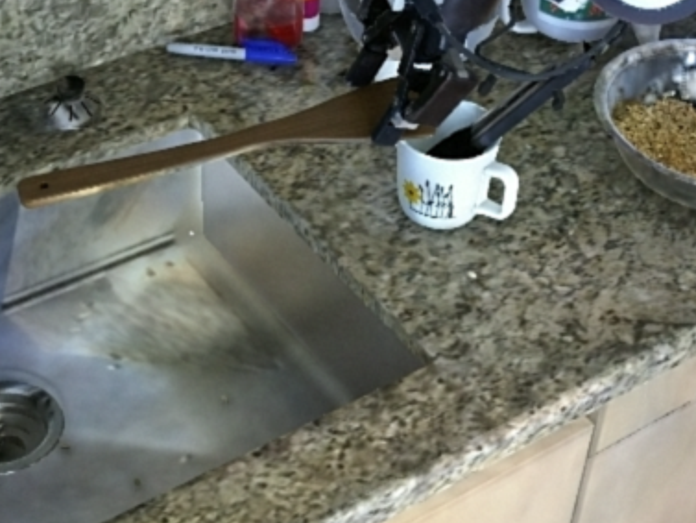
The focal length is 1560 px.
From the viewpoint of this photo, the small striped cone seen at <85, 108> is 1.5m away.
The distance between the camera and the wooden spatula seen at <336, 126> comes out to 1.2m.
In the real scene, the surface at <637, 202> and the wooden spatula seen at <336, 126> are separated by 0.4m, point to point.
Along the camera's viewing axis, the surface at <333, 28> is 1.7m out.
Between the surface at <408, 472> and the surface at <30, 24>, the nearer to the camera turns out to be the surface at <408, 472>.
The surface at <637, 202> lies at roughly 1.5m from the camera.
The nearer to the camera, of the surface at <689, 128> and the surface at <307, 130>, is the surface at <307, 130>.
